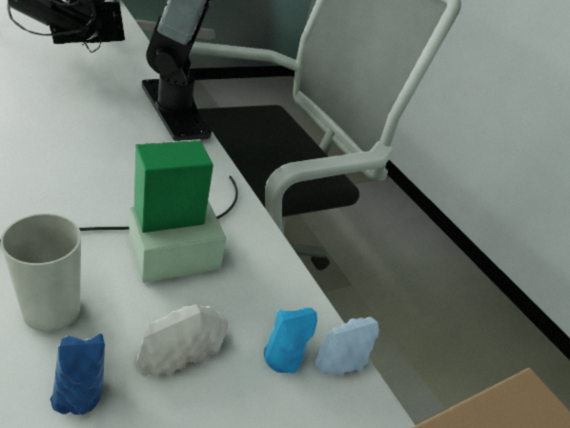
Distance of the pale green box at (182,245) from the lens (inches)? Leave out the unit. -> 23.8
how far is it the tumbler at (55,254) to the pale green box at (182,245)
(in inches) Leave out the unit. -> 5.5
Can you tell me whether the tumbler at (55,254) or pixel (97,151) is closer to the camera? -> tumbler at (55,254)
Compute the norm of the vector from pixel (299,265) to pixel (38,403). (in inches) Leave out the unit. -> 14.2
